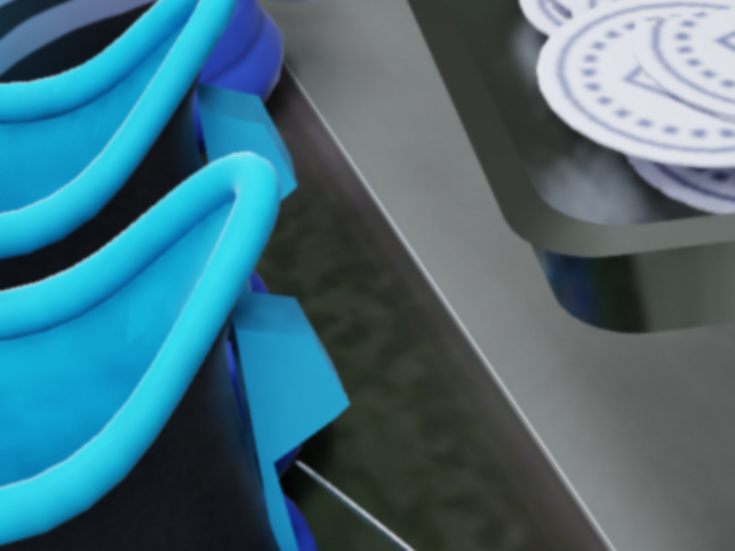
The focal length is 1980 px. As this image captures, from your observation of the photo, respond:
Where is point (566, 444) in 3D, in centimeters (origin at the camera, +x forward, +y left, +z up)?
(45.1, -4.5, -3.8)

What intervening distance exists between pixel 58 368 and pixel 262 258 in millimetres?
172

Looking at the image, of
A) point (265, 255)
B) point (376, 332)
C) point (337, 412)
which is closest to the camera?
point (337, 412)

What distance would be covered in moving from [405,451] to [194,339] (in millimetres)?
146

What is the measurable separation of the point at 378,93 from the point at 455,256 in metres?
0.105

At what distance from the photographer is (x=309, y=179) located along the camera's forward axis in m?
0.572

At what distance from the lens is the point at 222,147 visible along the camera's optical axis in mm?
414

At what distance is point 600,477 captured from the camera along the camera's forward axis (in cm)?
43.9

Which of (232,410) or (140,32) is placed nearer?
(232,410)

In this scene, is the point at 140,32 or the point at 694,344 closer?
the point at 140,32

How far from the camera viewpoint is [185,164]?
408 millimetres

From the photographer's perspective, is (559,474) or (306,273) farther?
(306,273)

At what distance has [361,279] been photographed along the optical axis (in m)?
0.522

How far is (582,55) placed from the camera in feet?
1.088

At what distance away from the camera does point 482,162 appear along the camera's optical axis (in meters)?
0.294

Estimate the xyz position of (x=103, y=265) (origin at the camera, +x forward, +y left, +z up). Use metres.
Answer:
(0.355, 0.048, 0.002)

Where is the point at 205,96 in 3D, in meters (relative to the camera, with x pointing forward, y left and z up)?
(0.417, 0.034, 0.038)

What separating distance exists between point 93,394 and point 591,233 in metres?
0.128

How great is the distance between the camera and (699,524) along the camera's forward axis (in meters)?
0.422

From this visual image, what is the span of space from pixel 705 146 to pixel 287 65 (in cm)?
34.0

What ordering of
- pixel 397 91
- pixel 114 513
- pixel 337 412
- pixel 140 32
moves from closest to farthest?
pixel 114 513 < pixel 337 412 < pixel 140 32 < pixel 397 91

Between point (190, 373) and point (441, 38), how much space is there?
0.069 m

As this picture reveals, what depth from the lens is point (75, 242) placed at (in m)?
0.396
